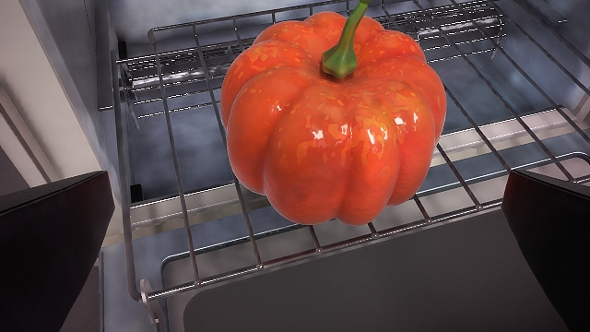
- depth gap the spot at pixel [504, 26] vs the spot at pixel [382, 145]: 17.7 centimetres
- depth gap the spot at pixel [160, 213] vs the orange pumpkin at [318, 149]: 8.8 centimetres
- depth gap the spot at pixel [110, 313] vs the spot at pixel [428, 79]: 4.2 centimetres
